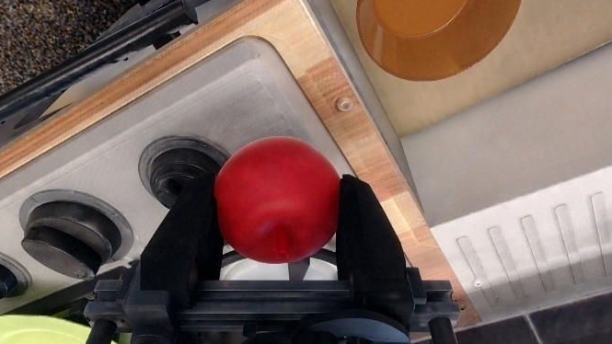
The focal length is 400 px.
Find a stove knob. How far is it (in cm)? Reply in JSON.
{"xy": [86, 230], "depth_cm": 20.2}
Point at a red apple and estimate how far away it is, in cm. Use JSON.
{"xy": [258, 194], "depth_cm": 11.9}
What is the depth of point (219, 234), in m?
0.13
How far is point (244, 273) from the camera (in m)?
0.23
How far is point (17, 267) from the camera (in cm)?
23.7
